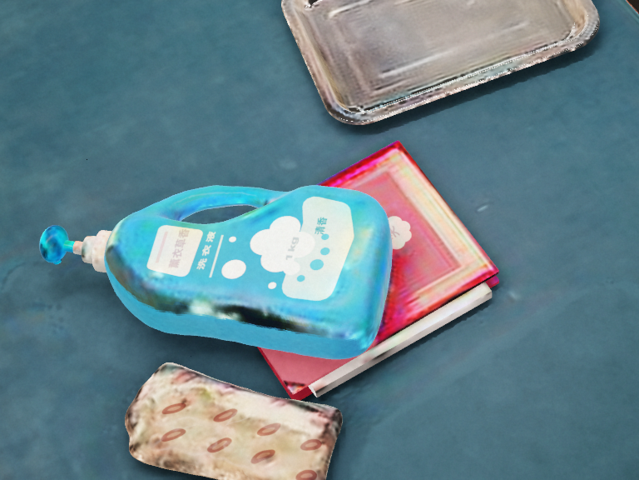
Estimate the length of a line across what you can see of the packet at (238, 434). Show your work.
True span ~ 16.6 cm
Edge pixels: (129, 405), (330, 459)
Span in pixels = sqrt((330 - 129)**2 + (459 - 405)**2) = 208 px
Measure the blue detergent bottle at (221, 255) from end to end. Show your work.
True span ~ 22.7 cm
Edge pixels: (108, 238), (389, 282)
Span in pixels = sqrt((389 - 108)**2 + (282 - 238)**2) = 284 px
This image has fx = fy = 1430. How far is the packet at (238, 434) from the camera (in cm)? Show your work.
Depth = focal length * true span / span in pixels = 1430 * 16.6 / 208 = 114.1 cm
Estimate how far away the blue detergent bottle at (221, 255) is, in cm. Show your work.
Depth = focal length * true span / span in pixels = 1430 * 22.7 / 284 = 114.3 cm
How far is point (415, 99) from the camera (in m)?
1.262
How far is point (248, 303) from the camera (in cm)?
109.5
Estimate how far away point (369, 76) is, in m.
1.305
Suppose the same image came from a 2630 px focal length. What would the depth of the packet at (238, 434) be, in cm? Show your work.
Depth = focal length * true span / span in pixels = 2630 * 16.6 / 208 = 209.9 cm
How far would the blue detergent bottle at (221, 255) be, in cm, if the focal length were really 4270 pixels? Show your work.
Depth = focal length * true span / span in pixels = 4270 * 22.7 / 284 = 341.3 cm
